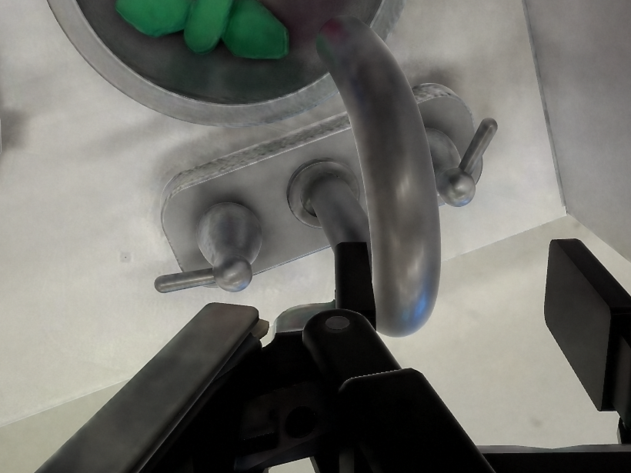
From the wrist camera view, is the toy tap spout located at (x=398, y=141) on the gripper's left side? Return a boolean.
true
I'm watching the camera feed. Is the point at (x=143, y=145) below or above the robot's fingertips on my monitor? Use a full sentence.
The point at (x=143, y=145) appears above the robot's fingertips in the 2D image.
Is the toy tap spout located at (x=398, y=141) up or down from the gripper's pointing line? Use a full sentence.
To aim directly at the toy tap spout located at (x=398, y=141), the end effector must shift, in its own frame, up.
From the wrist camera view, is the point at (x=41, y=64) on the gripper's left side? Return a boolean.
true
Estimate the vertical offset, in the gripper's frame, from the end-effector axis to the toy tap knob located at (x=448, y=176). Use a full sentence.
The up/down offset of the toy tap knob located at (x=448, y=176) from the tool axis, in the gripper frame, is 0.6 inches down.
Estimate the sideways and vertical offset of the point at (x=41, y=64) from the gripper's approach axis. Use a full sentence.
In the gripper's own frame, pointing the fingers straight at the point at (x=41, y=64) calls for a shift of 6.1 inches left and 1.0 inches up.
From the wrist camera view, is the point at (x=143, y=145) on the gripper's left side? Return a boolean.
true
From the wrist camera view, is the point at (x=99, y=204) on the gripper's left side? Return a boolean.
true
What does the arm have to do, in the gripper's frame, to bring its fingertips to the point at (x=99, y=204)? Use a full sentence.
The hand-frame displacement from the fingertips to the point at (x=99, y=204) is 5.4 inches left, 1.6 inches down and 6.4 inches forward.
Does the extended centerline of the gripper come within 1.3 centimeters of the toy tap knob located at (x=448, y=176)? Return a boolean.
false
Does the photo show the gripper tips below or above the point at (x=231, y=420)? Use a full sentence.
The gripper tips appear above the point at (x=231, y=420) in the photo.
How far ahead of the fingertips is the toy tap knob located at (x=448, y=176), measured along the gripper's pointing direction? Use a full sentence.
Ignoring sideways offset, the toy tap knob located at (x=448, y=176) is ahead of the fingertips along the tool axis by 5.0 inches.
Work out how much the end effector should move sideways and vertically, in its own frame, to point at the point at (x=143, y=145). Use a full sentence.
Aligning the claw with the point at (x=143, y=145) in the end effector's frame takes 4.6 inches left and 0.5 inches down.
